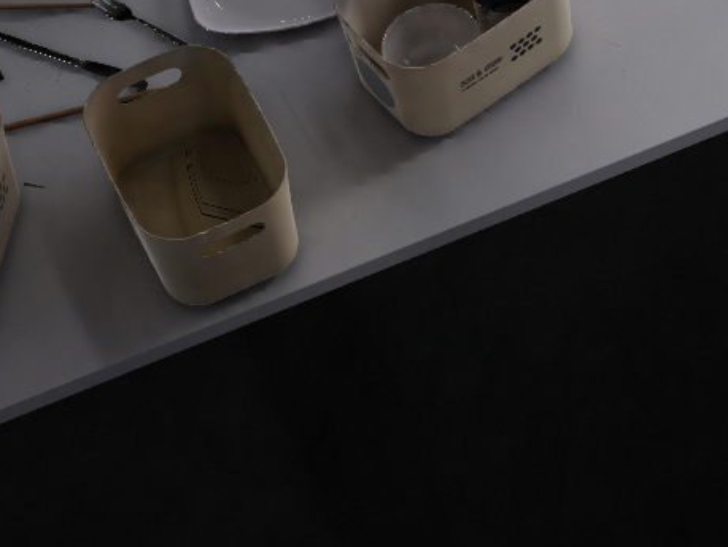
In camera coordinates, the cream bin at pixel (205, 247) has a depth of 4.51m.
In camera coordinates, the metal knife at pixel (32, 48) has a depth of 4.70m.
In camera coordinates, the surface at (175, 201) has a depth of 4.55m.
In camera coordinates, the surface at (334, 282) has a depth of 4.48m.
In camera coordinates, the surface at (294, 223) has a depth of 4.46m.
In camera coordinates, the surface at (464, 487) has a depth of 5.18m.
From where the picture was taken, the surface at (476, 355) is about 5.29m away.
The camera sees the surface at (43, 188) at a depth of 4.59m.
